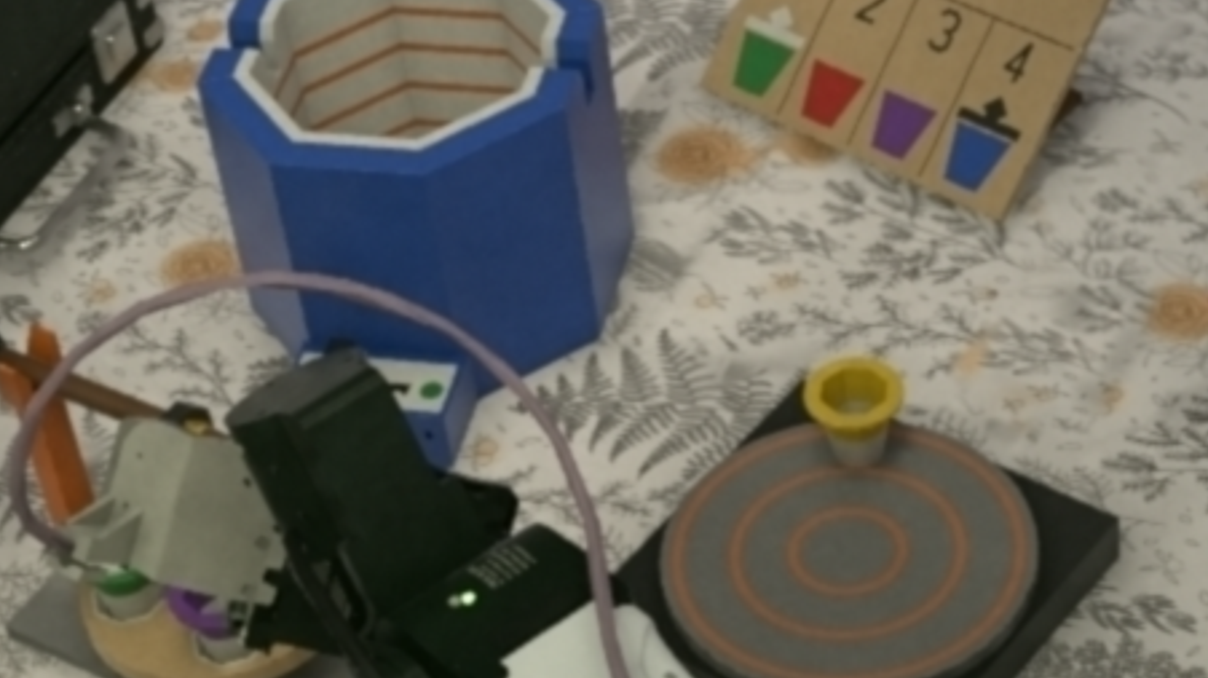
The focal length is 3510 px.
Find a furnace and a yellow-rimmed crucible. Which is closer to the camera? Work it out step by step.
Furnace: at (408, 62), depth ≈ 178.3 cm
Yellow-rimmed crucible: at (855, 440), depth ≈ 158.4 cm
Compare the depths: 158.4 < 178.3
Answer: yellow-rimmed crucible
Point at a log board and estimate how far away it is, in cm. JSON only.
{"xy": [842, 17], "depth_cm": 182.0}
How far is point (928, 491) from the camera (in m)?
1.585
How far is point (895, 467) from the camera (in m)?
1.598
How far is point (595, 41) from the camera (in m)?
1.677
